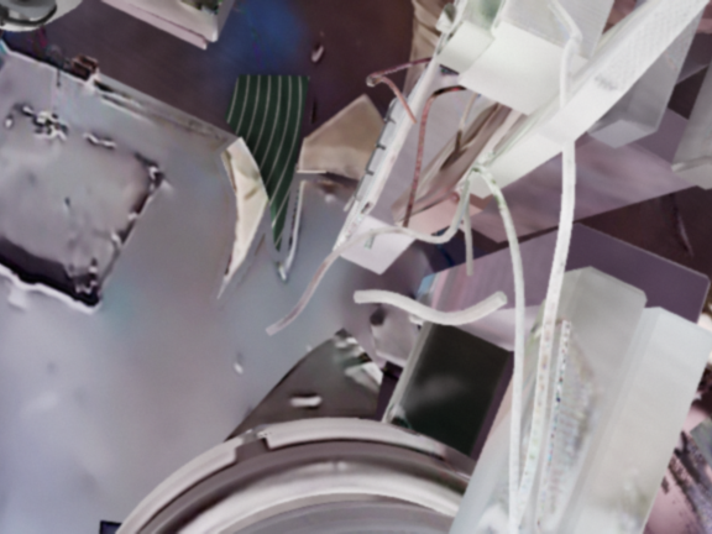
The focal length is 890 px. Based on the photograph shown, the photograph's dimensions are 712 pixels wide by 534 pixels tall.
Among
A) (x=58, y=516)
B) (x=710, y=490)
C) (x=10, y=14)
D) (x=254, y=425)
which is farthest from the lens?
(x=710, y=490)

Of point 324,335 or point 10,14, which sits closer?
point 10,14

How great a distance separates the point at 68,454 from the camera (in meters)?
0.771

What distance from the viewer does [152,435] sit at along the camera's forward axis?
30.75 inches

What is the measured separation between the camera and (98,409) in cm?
77.7

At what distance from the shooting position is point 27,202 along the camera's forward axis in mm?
783

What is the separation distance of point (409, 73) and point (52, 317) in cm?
39.0

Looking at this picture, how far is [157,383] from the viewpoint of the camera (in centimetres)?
78.5

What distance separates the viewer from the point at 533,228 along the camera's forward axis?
72.0cm

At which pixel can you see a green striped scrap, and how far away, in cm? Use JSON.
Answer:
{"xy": [266, 97], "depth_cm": 81.2}

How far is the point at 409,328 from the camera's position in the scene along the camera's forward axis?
0.812m

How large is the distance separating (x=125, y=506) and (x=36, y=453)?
88 mm

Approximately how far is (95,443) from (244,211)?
239 millimetres

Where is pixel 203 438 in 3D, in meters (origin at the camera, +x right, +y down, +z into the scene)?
(-0.134, 0.151, 0.786)

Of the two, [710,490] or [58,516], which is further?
[710,490]

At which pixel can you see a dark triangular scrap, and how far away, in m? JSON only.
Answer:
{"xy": [319, 382], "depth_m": 0.659}

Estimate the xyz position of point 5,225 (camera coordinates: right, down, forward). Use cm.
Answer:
(-30.4, -3.6, 77.9)

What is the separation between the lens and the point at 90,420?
2.544ft

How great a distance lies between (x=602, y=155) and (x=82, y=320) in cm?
48.4

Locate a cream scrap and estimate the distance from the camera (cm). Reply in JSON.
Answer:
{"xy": [257, 203], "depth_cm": 80.0}
